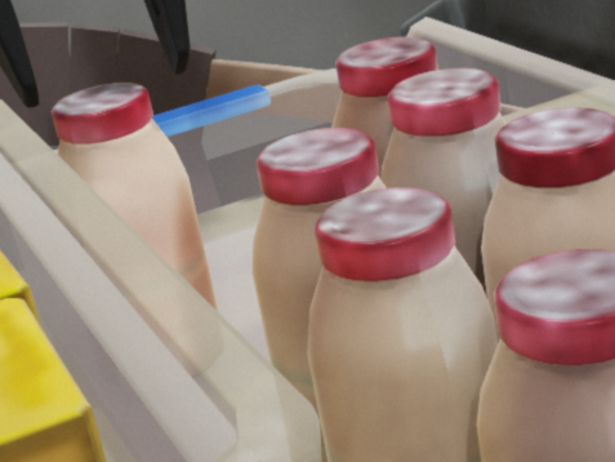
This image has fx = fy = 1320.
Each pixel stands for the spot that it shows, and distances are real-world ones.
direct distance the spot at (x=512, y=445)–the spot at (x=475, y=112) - 109 mm.
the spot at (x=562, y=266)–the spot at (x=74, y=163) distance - 162 mm.
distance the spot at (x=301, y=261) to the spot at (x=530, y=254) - 48 mm.
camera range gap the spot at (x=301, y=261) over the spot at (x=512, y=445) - 69 mm.
